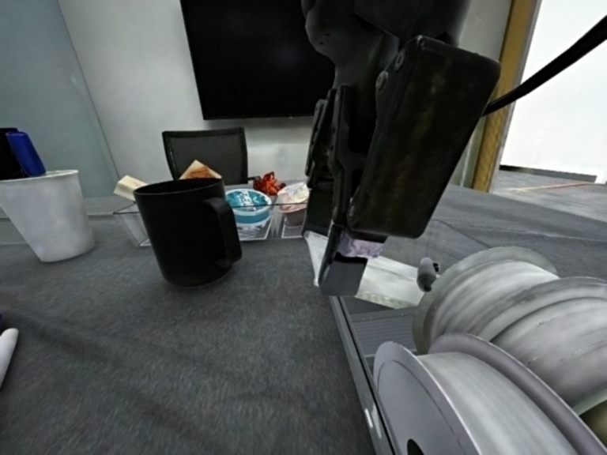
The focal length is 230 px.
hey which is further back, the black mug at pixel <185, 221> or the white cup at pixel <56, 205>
white cup
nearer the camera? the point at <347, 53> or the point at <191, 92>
point at <347, 53>
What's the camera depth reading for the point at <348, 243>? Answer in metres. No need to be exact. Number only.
0.10
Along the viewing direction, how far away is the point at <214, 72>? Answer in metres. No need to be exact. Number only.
1.51
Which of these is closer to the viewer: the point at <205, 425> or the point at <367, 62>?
point at <367, 62>
